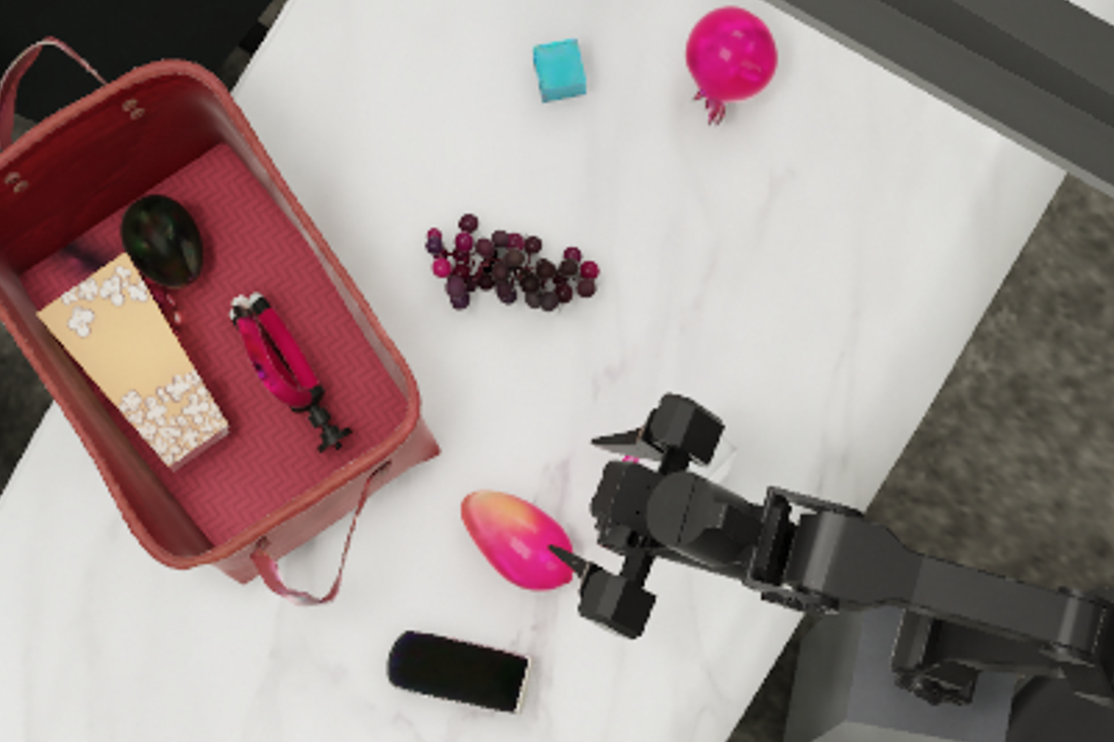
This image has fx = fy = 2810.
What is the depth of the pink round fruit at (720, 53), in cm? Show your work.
True size ≈ 8.1 cm
Endpoints: (697, 21), (752, 96)
Apparent size = √((752 − 697)² + (96 − 21)²) = 93 px
Distance = focal length × true size ÷ apparent size = 2810 × 8.1 ÷ 93 = 244.7 cm
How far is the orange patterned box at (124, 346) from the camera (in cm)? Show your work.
True size ≈ 17.7 cm
Endpoints: (81, 283), (199, 455)
Apparent size = √((199 − 81)² + (455 − 283)²) = 209 px
Distance = focal length × true size ÷ apparent size = 2810 × 17.7 ÷ 209 = 238.0 cm
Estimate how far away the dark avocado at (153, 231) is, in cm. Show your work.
True size ≈ 8.7 cm
Endpoints: (128, 206), (199, 277)
Apparent size = √((199 − 128)² + (277 − 206)²) = 100 px
Distance = focal length × true size ÷ apparent size = 2810 × 8.7 ÷ 100 = 244.5 cm
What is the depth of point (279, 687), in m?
2.47
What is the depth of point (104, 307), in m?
2.41
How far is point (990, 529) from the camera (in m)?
3.19
